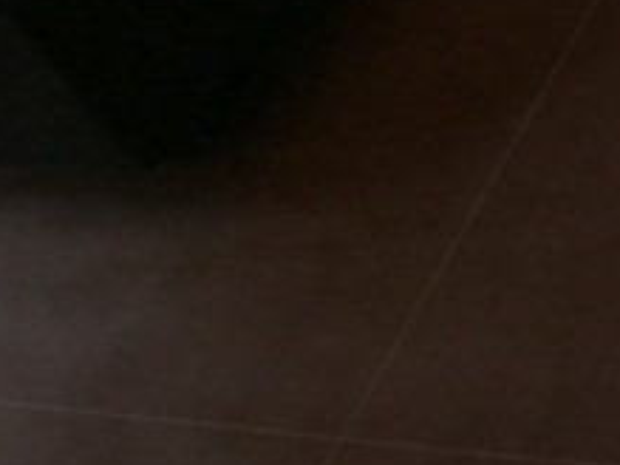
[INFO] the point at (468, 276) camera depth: 5.9 feet
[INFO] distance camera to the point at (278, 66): 6.9 feet
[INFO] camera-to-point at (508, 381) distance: 5.6 feet
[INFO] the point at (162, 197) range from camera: 6.8 feet
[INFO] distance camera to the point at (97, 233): 6.9 feet
